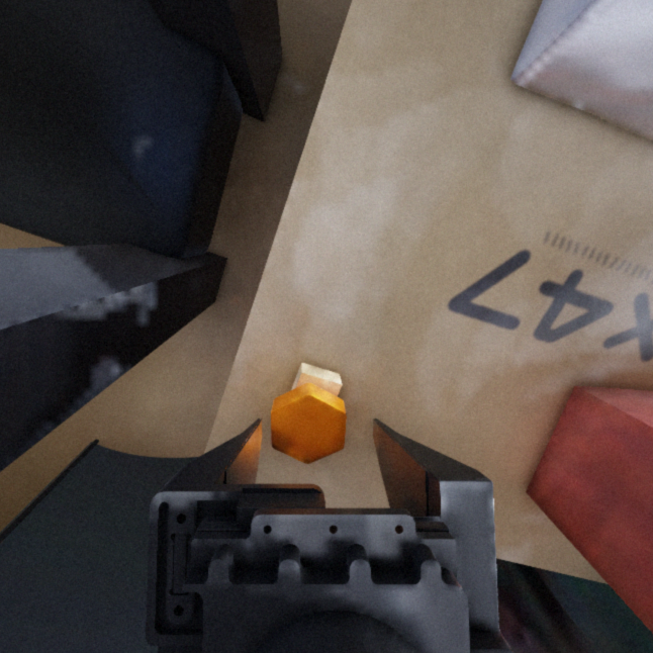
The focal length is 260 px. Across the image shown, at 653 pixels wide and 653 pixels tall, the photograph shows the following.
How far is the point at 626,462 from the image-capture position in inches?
7.23

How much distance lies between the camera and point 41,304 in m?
0.20

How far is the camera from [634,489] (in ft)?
0.59

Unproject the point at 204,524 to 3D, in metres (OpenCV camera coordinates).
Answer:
(-0.041, 0.064, 0.084)

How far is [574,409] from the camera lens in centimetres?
21.4

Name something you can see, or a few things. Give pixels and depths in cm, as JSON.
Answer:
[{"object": "orange hexagonal block", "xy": [311, 426], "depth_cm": 16.7}, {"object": "light rectangular block", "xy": [328, 382], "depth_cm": 17.5}]

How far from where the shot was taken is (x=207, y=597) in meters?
0.07

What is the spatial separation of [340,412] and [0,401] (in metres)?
0.26

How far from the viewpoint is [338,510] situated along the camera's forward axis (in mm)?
84

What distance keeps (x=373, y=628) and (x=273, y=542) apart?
0.03 metres

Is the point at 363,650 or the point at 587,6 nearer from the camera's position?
the point at 363,650

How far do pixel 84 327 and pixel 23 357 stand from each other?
0.06 m

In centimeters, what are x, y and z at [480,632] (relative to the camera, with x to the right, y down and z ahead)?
(5.3, 10.9, 10.4)

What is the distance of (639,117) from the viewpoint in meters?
0.15

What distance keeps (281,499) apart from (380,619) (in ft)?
0.13

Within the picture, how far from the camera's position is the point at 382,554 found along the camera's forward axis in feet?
0.27

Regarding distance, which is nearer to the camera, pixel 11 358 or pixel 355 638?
pixel 355 638

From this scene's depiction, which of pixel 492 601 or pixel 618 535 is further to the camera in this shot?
pixel 618 535
